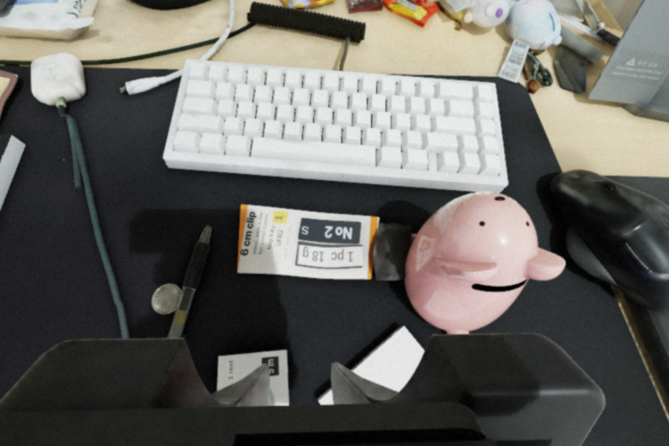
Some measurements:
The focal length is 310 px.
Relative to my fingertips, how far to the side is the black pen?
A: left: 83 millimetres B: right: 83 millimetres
A

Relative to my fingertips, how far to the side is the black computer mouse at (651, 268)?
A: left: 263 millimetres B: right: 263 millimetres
B

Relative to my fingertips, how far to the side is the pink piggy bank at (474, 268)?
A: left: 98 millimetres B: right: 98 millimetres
B

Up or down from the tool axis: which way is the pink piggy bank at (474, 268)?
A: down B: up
B

